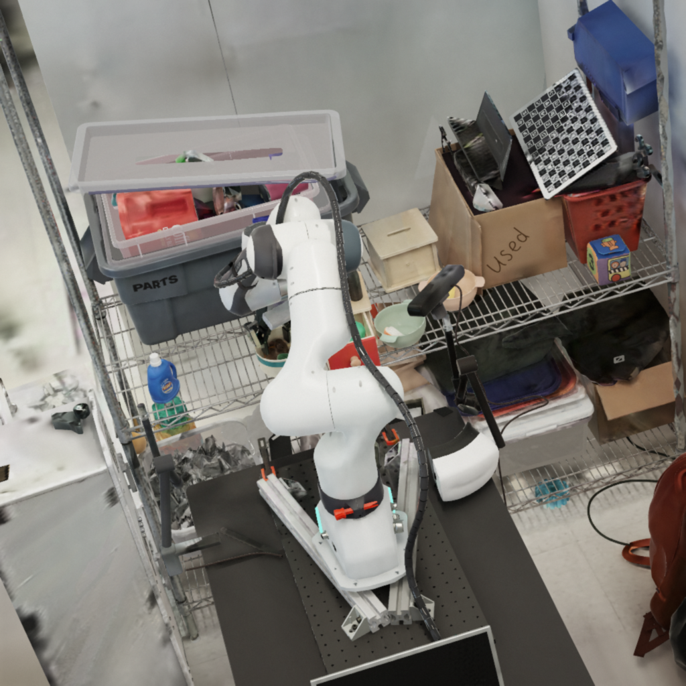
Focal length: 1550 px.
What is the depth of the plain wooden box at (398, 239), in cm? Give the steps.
Physical span: about 18.2 cm
Edges: (391, 215), (413, 284)
Span in pixels = sqrt((413 - 391)^2 + (284 - 215)^2) = 72 px
Distance = focal length * physical span / span in pixels = 1550 * 18.2 / 72 = 391.8 cm
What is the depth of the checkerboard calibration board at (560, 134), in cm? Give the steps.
Physical span: about 20.6 cm
Edges: (523, 153), (601, 113)
Span in pixels = sqrt((601 - 523)^2 + (153 - 113)^2) = 88 px
Distance = focal length * physical span / span in pixels = 1550 * 20.6 / 88 = 362.8 cm
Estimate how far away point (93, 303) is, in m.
3.86
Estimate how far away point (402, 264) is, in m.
3.70
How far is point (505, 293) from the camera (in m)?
4.19
